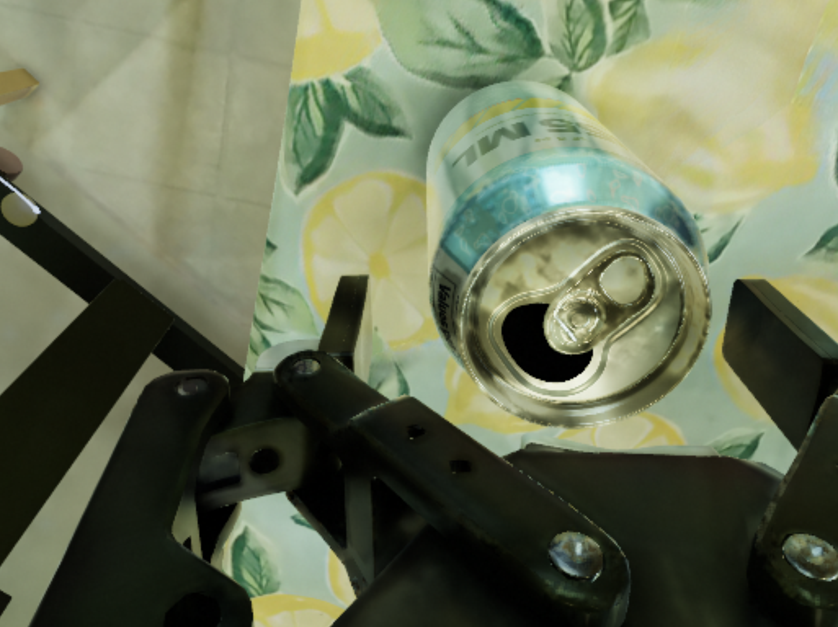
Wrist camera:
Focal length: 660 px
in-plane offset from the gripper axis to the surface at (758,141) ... Right: 96 mm / up: 18 mm.
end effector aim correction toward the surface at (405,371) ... Left: 38 mm / down: 86 mm.
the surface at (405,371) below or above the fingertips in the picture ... Below.
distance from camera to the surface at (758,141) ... 250 mm.
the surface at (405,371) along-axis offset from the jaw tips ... 94 mm.
